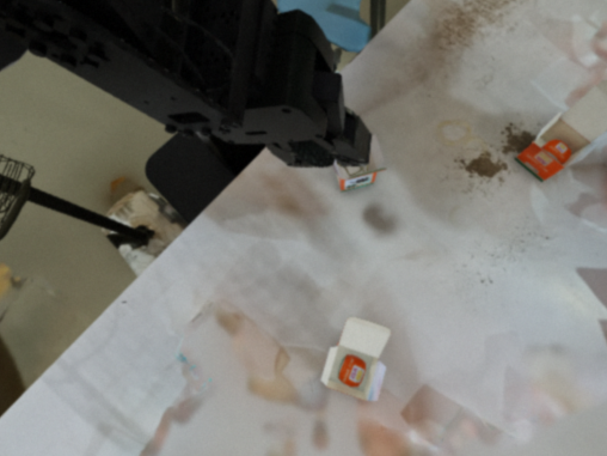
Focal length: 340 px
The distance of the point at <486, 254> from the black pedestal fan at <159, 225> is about 1222 millimetres.
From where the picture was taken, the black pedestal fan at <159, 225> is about 1351 millimetres away.
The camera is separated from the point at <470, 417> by 391 millimetres.
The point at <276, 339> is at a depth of 436 millimetres.
